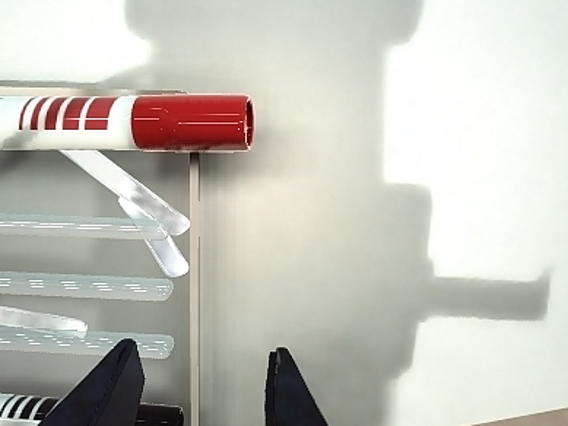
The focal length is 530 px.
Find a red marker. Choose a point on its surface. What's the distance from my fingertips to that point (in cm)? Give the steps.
Where the fingertips would meet: pixel (203, 372), depth ≈ 10.8 cm
Red marker: pixel (194, 120), depth ≈ 13.5 cm
Forward = object depth - fingertip depth = 13.5 - 10.8 = 2.7 cm
Right of the fingertips ≈ -0.5 cm
Down from the fingertips ≈ -5.6 cm
Straight-line distance = √(forward² + right² + down²) = √(2.7² + (-0.5)² + (-5.6)²) = 6.2 cm
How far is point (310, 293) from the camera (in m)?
0.176
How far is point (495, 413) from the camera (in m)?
0.181
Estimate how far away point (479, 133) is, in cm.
16.0
